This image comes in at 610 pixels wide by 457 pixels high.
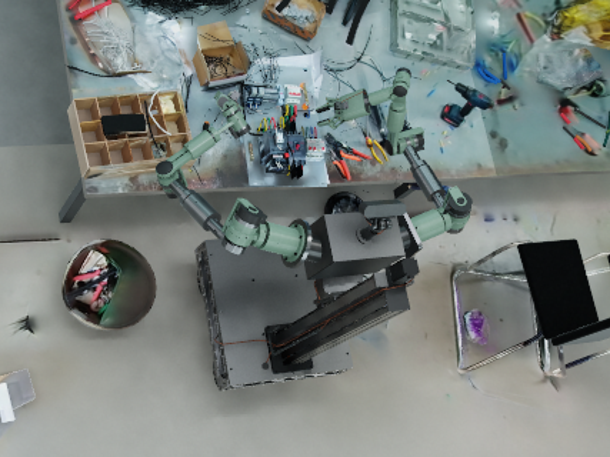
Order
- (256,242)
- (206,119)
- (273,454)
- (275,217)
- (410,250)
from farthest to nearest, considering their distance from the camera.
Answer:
1. (275,217)
2. (273,454)
3. (206,119)
4. (410,250)
5. (256,242)

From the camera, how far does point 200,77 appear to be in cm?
421.2

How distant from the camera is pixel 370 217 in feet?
11.70

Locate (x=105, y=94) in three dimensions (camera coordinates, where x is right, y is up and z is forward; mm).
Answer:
(-730, 488, 4065)

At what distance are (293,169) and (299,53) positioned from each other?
527mm

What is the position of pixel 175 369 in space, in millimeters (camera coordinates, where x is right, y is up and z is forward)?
(-529, -573, 4530)

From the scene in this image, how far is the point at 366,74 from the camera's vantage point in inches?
179.11

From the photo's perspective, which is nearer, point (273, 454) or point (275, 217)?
point (273, 454)

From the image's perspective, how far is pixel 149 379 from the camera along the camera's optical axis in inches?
176.21

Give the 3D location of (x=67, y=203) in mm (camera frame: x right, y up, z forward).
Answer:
(-931, 98, 4372)

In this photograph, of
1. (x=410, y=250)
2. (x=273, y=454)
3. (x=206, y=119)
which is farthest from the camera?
(x=273, y=454)

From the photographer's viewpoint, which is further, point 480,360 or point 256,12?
point 480,360

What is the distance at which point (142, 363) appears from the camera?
4.48 m

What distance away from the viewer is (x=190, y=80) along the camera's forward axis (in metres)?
4.22

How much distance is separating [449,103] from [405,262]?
134.7cm

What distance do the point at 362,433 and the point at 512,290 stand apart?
1080mm

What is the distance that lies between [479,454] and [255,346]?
1.30m

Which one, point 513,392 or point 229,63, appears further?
point 513,392

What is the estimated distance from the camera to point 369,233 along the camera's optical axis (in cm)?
365.7

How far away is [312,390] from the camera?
15.550 feet

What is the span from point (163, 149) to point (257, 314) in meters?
0.78

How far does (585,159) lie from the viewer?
4872 millimetres

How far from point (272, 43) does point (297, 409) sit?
1.52m
